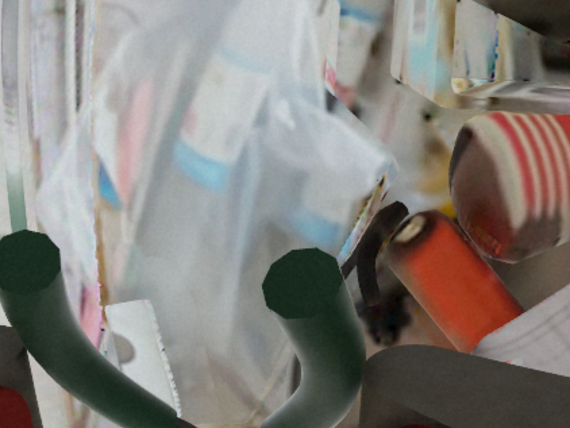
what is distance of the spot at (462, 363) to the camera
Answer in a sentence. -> The spot at (462, 363) sits about 0.098 metres away.
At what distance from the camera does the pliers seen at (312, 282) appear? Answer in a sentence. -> I'd estimate 0.080 metres.
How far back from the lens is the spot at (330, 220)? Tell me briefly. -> 0.194 metres or so.
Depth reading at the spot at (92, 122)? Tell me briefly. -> Roughly 0.205 metres from the viewpoint.
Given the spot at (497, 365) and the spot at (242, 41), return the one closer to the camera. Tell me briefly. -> Should be the spot at (497, 365).
